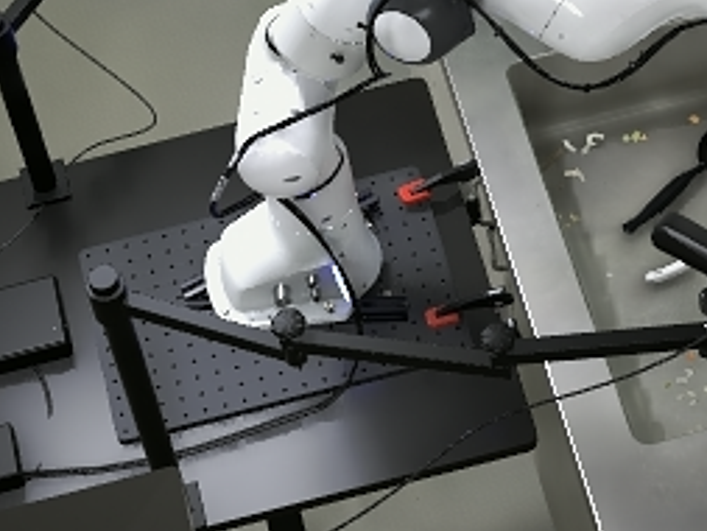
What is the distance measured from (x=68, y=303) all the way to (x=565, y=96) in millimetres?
758

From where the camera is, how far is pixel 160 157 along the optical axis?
12.525 feet

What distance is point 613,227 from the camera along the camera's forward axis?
388.1 centimetres

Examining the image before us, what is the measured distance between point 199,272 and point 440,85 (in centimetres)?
78.5

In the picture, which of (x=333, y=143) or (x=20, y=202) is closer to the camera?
(x=333, y=143)

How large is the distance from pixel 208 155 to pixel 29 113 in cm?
26.9

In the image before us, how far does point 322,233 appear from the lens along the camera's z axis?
3494 millimetres

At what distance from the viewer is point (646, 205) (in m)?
3.890

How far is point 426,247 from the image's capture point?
366.7 centimetres

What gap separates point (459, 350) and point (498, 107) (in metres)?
0.885

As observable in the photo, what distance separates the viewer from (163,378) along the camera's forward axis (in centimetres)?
359.6

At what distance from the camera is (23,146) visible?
371.4 centimetres

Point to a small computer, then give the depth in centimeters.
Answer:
(37, 303), 365.7 centimeters

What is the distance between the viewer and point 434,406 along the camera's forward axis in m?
3.540

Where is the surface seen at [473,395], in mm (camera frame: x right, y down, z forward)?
(148, 161, 3543)

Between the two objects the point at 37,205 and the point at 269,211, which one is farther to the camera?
the point at 37,205

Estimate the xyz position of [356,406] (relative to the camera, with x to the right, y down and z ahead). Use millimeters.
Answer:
(3, 175, 3554)
